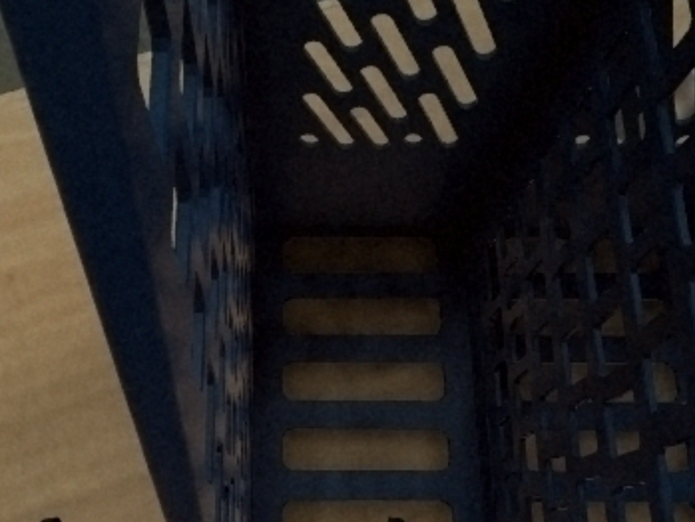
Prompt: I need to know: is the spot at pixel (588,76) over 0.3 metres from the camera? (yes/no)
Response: No

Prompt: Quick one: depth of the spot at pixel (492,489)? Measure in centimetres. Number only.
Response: 22.3

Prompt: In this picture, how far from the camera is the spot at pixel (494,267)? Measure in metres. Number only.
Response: 0.266

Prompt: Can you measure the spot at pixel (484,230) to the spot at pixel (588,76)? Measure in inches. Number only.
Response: 3.2

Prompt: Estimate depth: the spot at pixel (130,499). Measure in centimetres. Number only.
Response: 22.3

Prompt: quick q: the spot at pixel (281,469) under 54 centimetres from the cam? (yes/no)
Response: Yes

